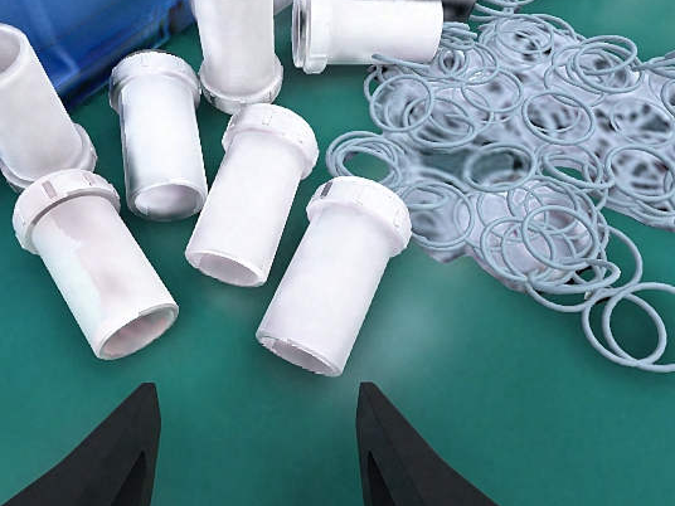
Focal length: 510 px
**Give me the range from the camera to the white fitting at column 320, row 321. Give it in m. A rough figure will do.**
I'd say 0.12 m.

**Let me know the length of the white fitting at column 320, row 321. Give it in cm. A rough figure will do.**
around 6 cm

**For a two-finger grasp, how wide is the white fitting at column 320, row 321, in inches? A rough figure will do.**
1 in

